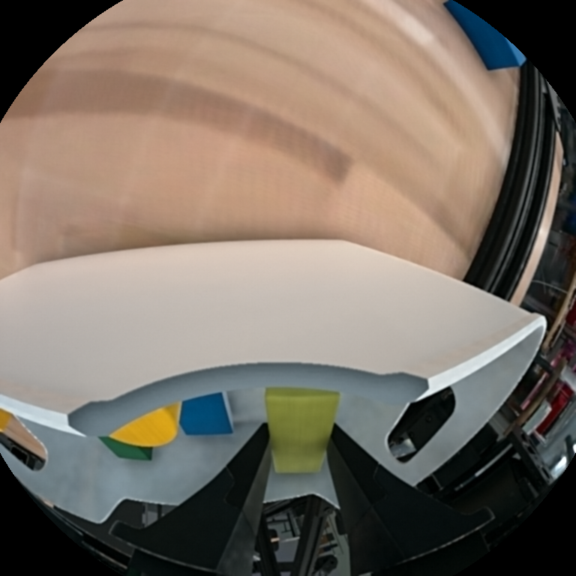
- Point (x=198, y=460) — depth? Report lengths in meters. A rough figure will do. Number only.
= 0.10
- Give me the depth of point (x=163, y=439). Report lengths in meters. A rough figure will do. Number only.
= 0.04
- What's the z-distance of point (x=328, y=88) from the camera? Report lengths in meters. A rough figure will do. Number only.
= 0.07
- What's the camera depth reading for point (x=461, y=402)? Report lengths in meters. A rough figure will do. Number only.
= 0.05
